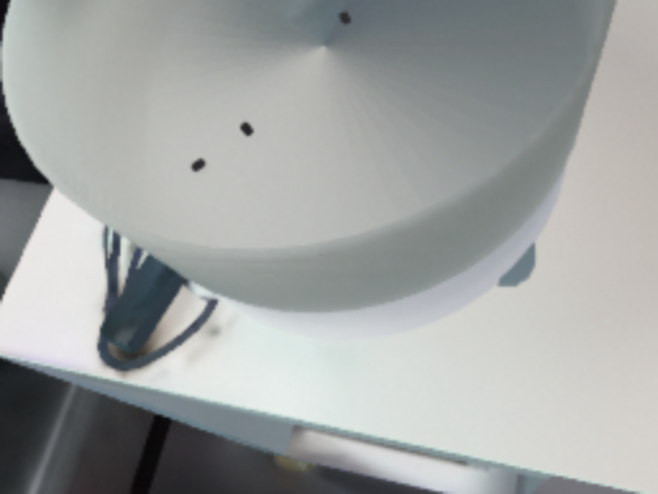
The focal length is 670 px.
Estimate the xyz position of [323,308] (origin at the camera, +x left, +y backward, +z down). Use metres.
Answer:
(0.001, -0.304, 0.026)

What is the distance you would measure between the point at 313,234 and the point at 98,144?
0.133 m

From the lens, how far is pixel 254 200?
1.053 ft

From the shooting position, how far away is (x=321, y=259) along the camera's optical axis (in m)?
0.240

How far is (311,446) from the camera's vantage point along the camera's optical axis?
3.053 ft

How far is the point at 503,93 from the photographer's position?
312 mm

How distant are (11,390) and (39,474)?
0.116 m

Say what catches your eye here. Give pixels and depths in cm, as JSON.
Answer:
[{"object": "dark looped cable", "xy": [160, 290], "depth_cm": 39.5}]

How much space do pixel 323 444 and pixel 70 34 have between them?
69.9 cm

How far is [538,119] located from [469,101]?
34 mm

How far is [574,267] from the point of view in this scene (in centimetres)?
36.4

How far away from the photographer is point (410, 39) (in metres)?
0.330

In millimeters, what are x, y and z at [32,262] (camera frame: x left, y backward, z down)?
(186, -446, 7)

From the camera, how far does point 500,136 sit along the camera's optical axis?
1.001ft

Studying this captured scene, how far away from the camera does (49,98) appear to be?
324mm
